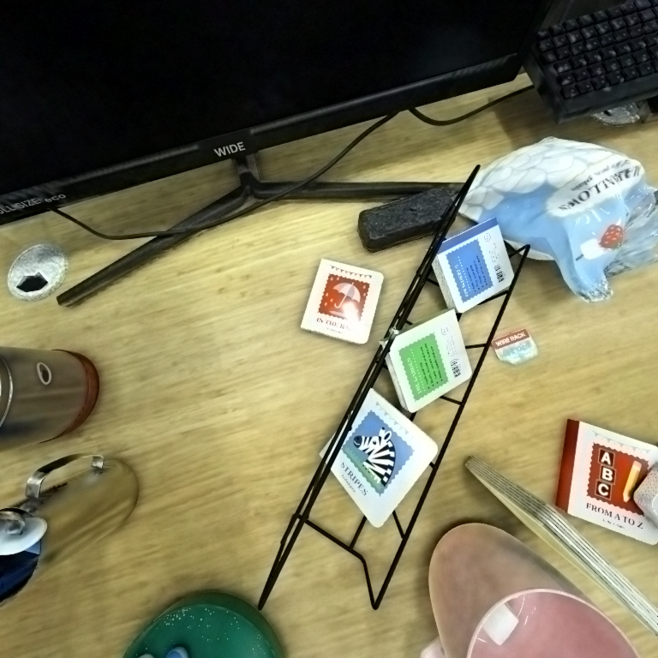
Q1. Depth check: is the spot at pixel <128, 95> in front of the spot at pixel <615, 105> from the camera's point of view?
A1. Yes

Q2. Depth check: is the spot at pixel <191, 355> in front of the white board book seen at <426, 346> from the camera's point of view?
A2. No

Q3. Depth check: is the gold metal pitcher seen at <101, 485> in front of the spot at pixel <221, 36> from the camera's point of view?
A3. No

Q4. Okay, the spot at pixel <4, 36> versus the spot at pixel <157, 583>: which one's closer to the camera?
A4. spot at pixel <4, 36>

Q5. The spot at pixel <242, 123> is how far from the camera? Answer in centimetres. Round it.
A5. 23

